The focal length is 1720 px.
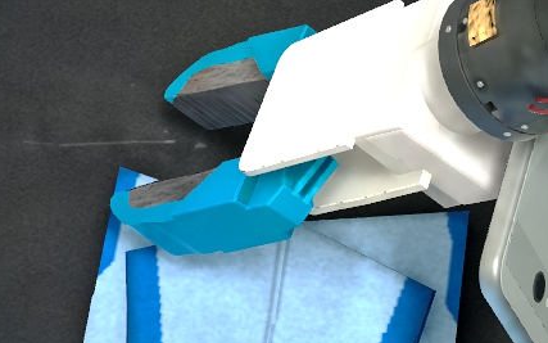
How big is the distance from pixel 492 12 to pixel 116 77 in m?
0.298

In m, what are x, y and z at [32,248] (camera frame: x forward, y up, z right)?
(0.774, -0.035, -0.109)

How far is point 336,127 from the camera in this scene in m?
0.632

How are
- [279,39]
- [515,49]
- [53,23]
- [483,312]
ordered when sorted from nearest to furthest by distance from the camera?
[515,49]
[279,39]
[483,312]
[53,23]

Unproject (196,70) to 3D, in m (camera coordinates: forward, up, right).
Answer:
(0.766, 0.045, -0.034)

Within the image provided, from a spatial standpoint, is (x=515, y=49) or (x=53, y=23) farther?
(x=53, y=23)

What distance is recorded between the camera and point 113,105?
32.04 inches

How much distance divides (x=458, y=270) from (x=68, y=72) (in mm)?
210

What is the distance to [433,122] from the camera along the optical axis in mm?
609

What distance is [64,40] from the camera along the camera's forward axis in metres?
0.832

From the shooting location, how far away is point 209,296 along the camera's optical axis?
74.9 centimetres

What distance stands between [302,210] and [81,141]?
17.1 cm

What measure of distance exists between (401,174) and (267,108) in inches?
2.93

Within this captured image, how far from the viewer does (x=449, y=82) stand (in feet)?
1.912

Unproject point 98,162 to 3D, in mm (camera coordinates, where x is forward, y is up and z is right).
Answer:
(798, 4, -82)

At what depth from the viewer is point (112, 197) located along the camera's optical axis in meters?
0.756

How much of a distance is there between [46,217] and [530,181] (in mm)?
267

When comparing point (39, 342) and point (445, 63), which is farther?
point (39, 342)

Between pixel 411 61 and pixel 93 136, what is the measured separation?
0.763 ft

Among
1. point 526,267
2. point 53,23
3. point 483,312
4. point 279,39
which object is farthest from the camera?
point 53,23

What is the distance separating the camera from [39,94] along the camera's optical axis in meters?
0.816

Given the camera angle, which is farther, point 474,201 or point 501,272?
point 474,201

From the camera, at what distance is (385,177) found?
0.643 meters
